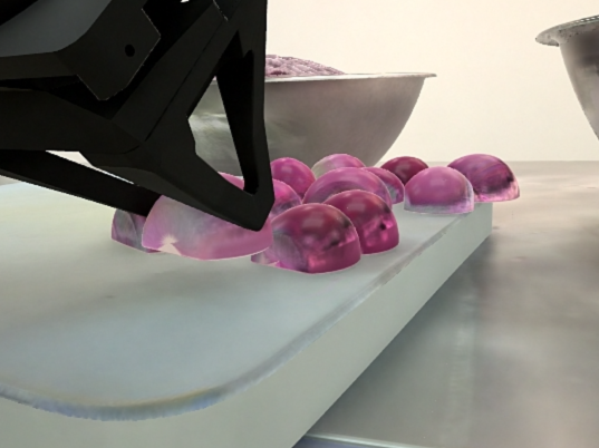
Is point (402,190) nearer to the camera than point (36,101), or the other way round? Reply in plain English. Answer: Looking at point (36,101) and point (402,190), the camera sits closer to point (36,101).
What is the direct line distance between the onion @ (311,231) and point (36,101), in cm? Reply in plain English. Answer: In the real scene, the onion @ (311,231) and point (36,101) are separated by 11.5 centimetres, point to point.
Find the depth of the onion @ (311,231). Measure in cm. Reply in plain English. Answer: In this image, the depth of the onion @ (311,231) is roughly 22.6 centimetres.
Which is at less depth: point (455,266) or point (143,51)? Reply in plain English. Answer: Weighing point (455,266) against point (143,51) for camera distance, the nearer is point (143,51).
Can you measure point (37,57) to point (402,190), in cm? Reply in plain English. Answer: The Euclidean distance from point (37,57) to point (402,190) measures 27.4 centimetres.
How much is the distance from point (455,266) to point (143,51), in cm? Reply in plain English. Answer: distance from point (455,266) to point (143,51) is roughly 22.9 centimetres
